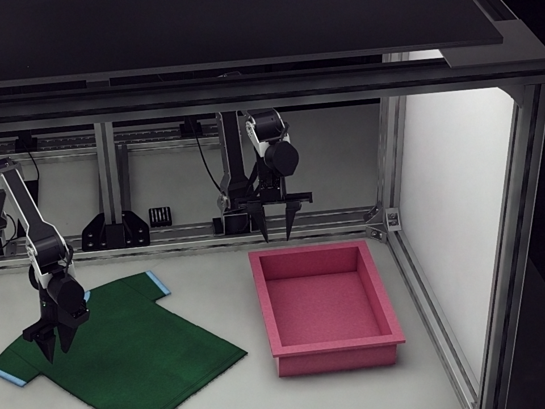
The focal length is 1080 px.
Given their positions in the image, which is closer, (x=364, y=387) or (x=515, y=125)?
(x=515, y=125)

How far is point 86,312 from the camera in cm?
215.1

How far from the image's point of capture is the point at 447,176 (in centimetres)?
223.9

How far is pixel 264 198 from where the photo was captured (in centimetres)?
224.1

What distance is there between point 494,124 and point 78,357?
1008 millimetres

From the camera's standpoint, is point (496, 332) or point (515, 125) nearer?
point (515, 125)

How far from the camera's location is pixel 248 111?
2288 mm

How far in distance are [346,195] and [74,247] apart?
72.5 centimetres

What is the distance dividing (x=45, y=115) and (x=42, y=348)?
2.520ft

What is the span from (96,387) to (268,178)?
0.559m

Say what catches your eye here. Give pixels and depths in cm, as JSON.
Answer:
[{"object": "tub", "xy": [315, 332], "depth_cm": 236.5}]

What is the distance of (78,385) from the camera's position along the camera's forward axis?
2.230 m

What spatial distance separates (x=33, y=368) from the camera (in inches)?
89.53

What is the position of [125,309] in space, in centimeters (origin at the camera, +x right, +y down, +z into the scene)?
(-33.3, 23.8, 243.7)

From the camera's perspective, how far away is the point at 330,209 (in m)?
2.779

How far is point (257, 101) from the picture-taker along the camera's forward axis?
1.598 meters

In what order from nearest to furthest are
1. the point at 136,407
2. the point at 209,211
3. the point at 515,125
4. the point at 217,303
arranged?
the point at 515,125 → the point at 136,407 → the point at 217,303 → the point at 209,211

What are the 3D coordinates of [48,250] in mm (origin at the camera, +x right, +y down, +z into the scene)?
(-436, 89, 2094)
